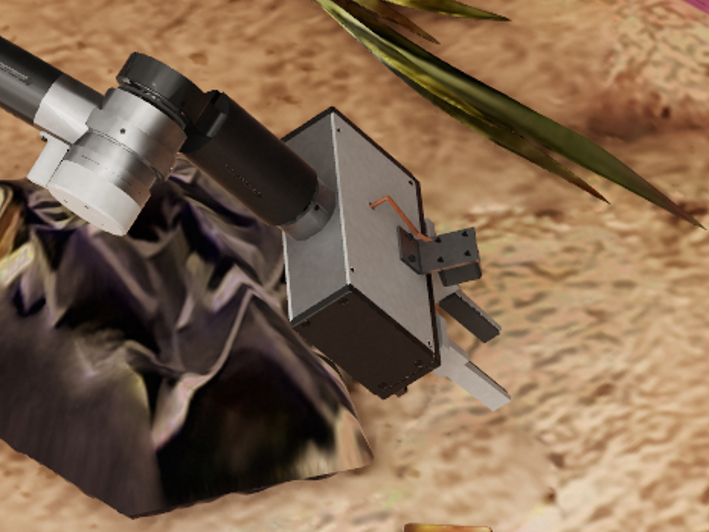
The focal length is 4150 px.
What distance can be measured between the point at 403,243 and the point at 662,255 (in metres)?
0.302

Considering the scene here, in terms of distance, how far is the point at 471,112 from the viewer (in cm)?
272.6

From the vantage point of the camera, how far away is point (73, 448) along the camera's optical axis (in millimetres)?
2527

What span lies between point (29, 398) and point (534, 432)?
1.020ft

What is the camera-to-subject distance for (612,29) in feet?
9.189

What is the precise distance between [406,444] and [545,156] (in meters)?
0.261

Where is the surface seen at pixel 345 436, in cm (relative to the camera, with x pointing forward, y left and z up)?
(252.2, 0.6, -10.4)

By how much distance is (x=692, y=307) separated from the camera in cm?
260.8

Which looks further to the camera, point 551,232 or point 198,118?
point 551,232

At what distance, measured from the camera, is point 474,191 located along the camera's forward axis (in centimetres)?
270.1

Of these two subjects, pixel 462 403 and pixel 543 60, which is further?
pixel 543 60

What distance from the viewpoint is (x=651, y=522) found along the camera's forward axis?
8.147ft

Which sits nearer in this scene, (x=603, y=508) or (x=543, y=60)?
(x=603, y=508)

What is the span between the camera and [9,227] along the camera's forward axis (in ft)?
8.639

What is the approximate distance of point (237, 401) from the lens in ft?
8.291

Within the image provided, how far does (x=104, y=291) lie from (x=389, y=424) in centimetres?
19.8

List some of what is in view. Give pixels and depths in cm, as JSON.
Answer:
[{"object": "green leafy plant cutting", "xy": [406, 61], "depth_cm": 277.0}]

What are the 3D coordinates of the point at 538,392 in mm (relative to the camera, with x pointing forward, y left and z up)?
(2568, -114, -78)
